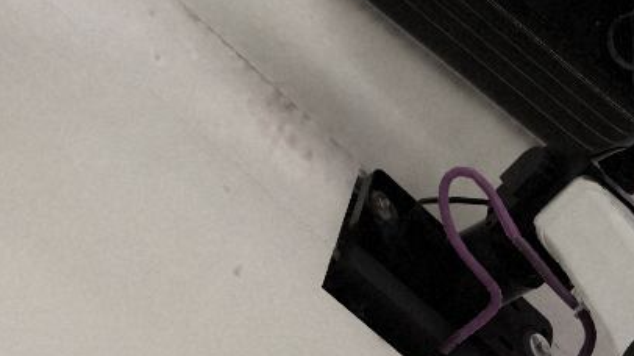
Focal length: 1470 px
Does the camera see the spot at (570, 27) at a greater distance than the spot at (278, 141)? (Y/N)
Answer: Y
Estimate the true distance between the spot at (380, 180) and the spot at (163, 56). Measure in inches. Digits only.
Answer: 7.5
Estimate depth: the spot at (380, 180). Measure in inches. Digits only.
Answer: 42.7
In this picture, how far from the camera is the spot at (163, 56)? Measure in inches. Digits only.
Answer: 39.7
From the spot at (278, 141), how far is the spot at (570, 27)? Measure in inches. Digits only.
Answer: 18.7
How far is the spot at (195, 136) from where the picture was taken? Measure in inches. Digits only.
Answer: 39.2
